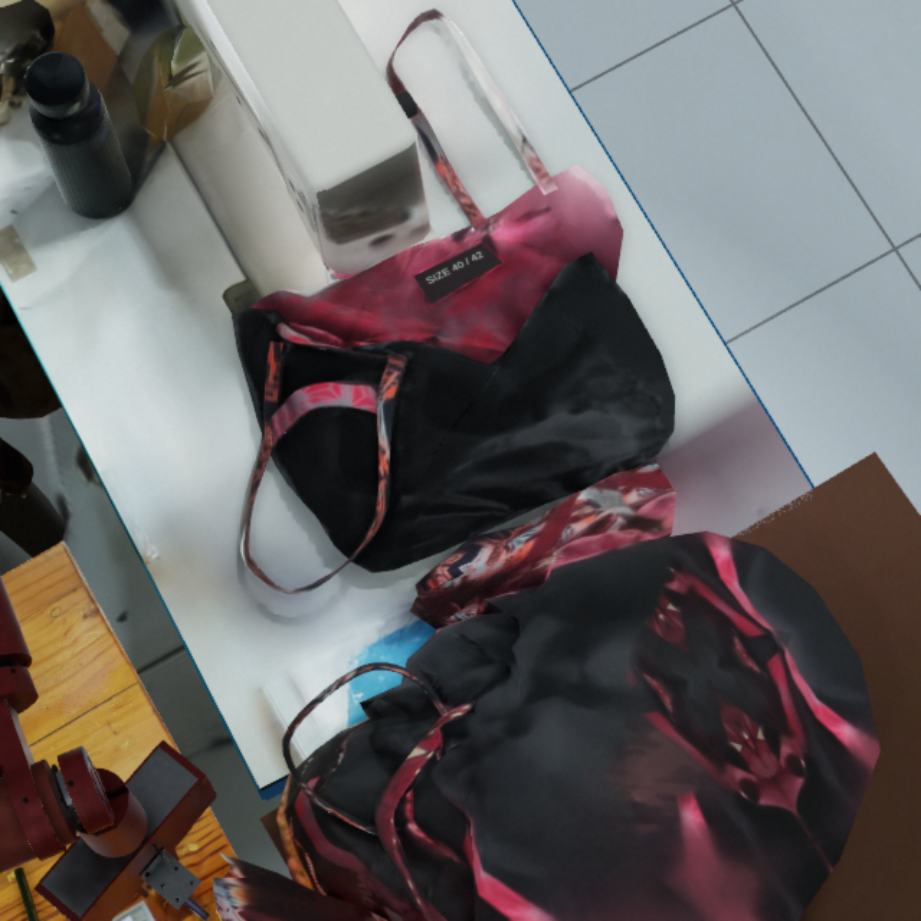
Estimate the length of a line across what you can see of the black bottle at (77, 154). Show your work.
Actual size ≈ 6.8 cm
Edge pixels: (49, 166), (117, 139)
Size in the image = √((117 - 49)² + (166 - 139)²) = 73 px
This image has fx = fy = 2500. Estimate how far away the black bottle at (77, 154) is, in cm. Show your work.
Depth = focal length · actual size / size in the image = 2500 · 6.8 / 73 = 232.9 cm
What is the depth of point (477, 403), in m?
2.234
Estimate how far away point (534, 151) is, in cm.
235.3
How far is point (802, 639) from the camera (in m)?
2.093
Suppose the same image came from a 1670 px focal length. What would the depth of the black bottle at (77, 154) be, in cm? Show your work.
Depth = focal length · actual size / size in the image = 1670 · 6.8 / 73 = 155.6 cm
